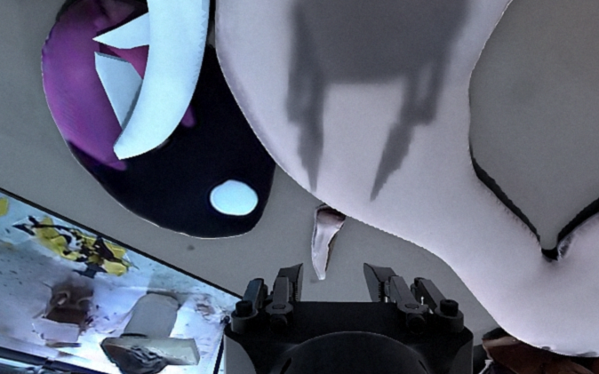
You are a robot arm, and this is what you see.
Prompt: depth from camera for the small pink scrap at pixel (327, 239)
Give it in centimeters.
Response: 29.7 cm

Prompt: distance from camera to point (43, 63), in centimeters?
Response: 19.5 cm

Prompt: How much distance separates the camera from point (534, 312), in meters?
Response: 0.332 m

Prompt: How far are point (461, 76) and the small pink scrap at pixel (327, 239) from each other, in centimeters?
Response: 17.9 cm

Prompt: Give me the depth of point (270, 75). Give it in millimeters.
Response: 191 mm

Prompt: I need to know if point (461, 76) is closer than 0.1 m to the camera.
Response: no

